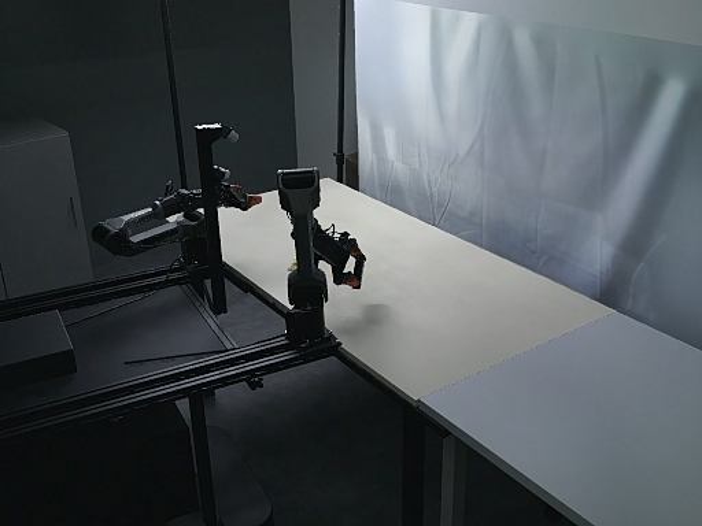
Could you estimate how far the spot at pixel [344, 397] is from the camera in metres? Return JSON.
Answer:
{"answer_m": 3.15}
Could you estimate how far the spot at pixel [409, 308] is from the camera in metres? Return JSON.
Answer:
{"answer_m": 2.22}
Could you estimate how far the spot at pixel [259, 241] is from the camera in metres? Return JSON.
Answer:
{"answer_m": 2.66}
